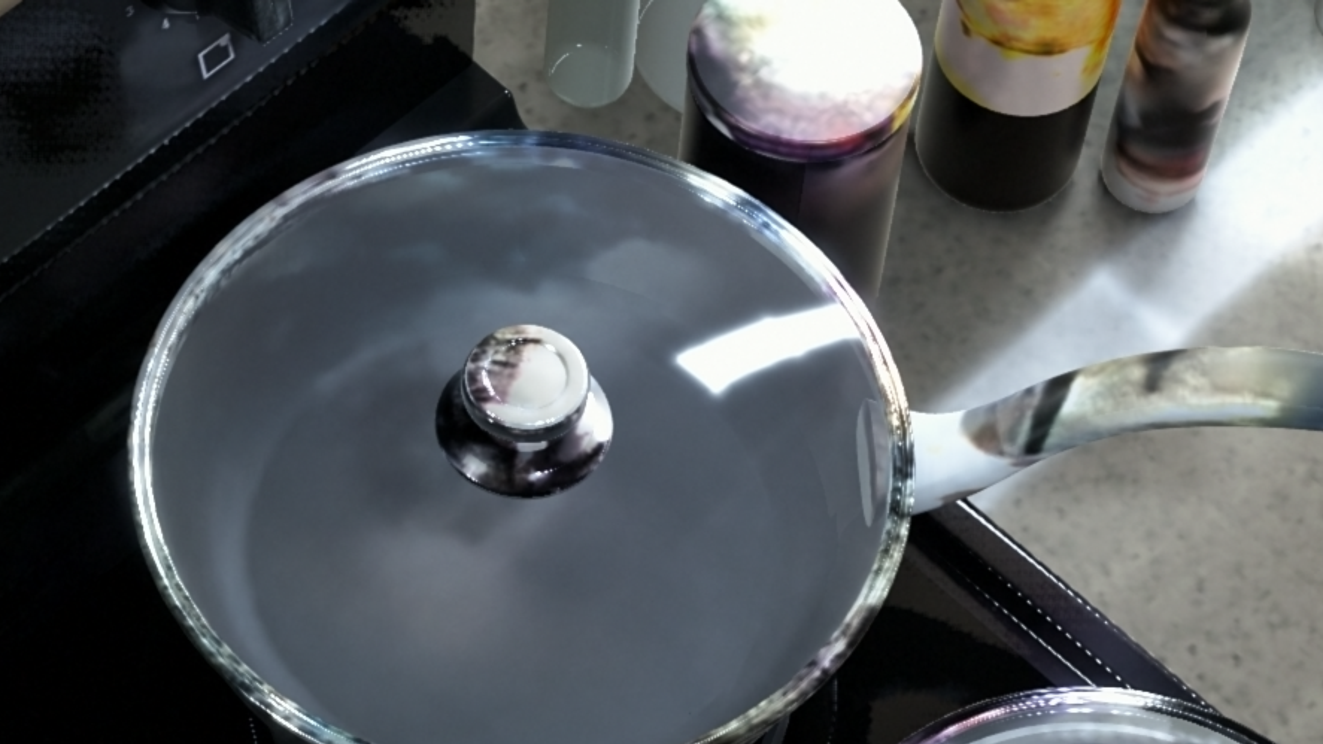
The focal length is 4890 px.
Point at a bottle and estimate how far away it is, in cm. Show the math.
Location: (1029, 69)
Edge pixels: (926, 78), (1091, 114)
Size in the image = √((1091 - 926)² + (114 - 78)²) = 169 px
Actual size ≈ 6.4 cm
Distance from the camera = focal length · actual size / size in the image = 4890 · 6.4 / 169 = 185.2 cm
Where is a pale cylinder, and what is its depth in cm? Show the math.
Location: (576, 54)
Edge pixels: (544, 49), (633, 56)
Size in the image = √((633 - 544)² + (56 - 49)²) = 89 px
Actual size ≈ 3.4 cm
Distance from the camera = focal length · actual size / size in the image = 4890 · 3.4 / 89 = 186.8 cm
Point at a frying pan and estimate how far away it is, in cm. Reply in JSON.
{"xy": [1314, 379], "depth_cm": 165.4}
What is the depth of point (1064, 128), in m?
1.836
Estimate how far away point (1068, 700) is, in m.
1.585
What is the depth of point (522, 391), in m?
1.618
